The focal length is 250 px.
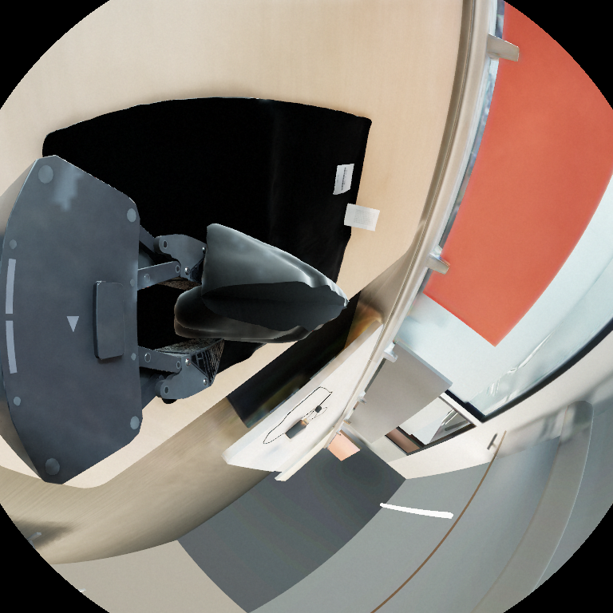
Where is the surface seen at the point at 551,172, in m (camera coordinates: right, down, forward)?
(0.512, -0.280, 0.290)

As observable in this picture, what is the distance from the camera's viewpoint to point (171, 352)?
126mm

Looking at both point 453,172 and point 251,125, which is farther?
point 453,172

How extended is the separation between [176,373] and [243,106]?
0.181 meters

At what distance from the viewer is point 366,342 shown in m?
0.859

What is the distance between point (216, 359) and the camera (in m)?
0.164

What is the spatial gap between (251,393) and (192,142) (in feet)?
2.350

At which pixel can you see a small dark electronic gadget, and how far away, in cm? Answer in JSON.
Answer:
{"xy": [294, 434], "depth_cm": 81.2}

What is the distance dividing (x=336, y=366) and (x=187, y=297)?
2.298ft

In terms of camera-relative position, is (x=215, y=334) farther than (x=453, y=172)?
No

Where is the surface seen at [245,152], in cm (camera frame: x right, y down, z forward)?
(-4.8, -12.0, 16.8)

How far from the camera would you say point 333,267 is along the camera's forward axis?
15.13 inches

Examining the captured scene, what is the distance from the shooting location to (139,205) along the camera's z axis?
0.443ft

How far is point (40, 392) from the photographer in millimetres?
30

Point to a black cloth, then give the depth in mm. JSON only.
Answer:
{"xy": [251, 295], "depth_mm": 149}

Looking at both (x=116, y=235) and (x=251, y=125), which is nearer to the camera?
(x=116, y=235)

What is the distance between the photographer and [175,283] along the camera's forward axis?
0.137m

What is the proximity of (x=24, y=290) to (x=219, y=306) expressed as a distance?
0.098m

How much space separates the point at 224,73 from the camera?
4.53 inches
